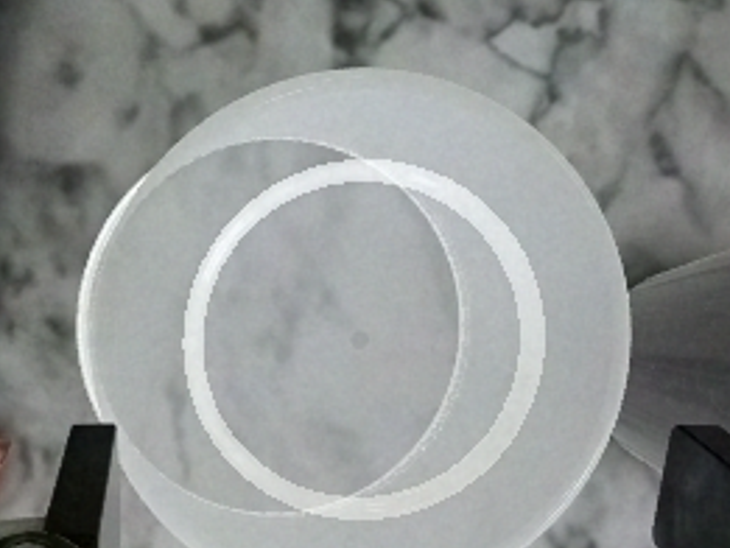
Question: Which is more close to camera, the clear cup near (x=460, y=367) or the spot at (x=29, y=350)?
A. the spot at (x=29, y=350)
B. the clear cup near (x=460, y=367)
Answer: B

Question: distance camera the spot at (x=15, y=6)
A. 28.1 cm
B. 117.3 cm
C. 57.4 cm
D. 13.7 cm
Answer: A

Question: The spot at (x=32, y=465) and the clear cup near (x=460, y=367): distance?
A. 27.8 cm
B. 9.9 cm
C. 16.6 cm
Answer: C

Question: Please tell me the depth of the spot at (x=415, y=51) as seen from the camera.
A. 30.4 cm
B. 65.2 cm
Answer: A

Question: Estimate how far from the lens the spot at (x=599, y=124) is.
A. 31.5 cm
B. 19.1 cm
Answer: A

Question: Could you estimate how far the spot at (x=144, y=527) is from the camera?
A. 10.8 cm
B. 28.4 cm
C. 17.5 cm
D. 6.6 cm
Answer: B

